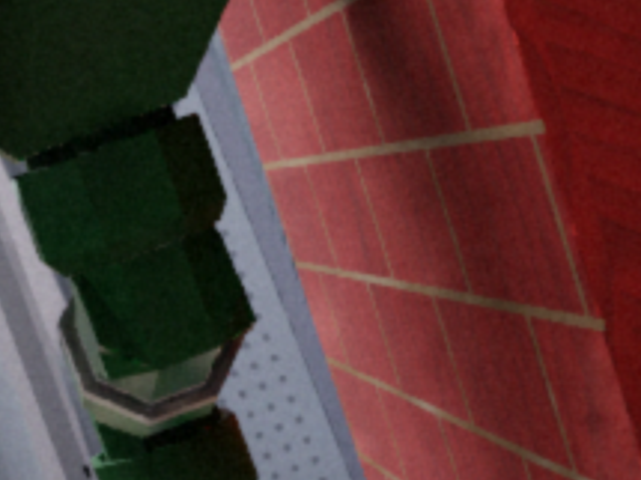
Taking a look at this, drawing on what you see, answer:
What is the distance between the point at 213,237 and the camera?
245 millimetres

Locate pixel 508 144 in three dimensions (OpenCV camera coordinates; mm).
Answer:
(23, -12, 211)

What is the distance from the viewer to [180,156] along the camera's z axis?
0.239 meters

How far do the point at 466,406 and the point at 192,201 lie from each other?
67 mm

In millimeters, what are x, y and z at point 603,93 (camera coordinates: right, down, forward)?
(32, -16, 198)

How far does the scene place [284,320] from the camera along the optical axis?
1.890 metres

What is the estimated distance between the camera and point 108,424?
306mm

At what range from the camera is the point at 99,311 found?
0.785 ft

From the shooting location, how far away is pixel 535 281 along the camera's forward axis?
21.8 cm

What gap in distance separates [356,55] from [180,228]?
0.170 ft

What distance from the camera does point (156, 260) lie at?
0.238 metres

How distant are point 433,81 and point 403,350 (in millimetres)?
89

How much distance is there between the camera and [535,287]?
21.9 cm

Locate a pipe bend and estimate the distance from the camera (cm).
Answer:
(156, 263), 23.8 cm
